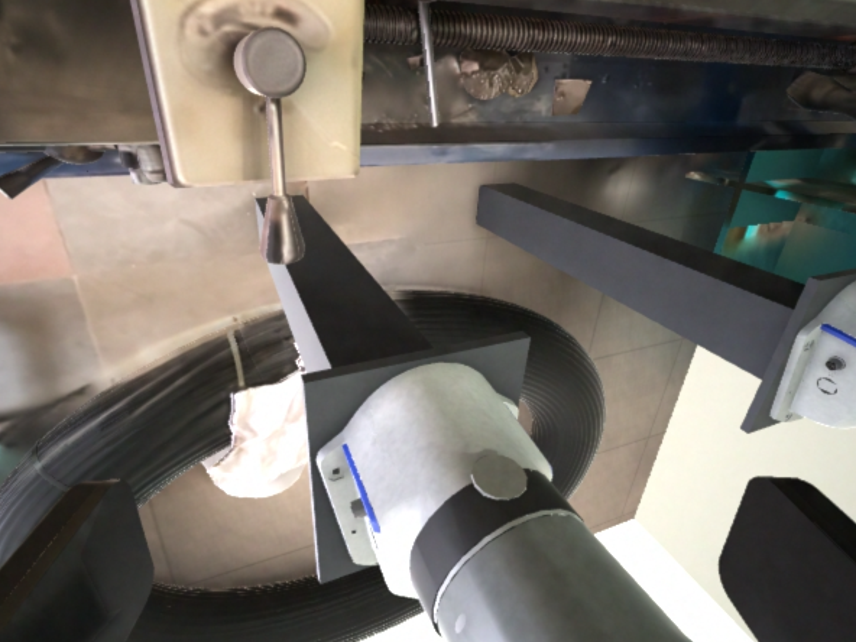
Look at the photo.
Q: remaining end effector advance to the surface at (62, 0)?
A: 9.8 inches
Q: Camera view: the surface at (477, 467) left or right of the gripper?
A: Right
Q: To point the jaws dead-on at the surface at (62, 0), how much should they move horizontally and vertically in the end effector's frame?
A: 7.9 inches left, 4.6 inches up
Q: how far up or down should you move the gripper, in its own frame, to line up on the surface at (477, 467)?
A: 6.0 inches down
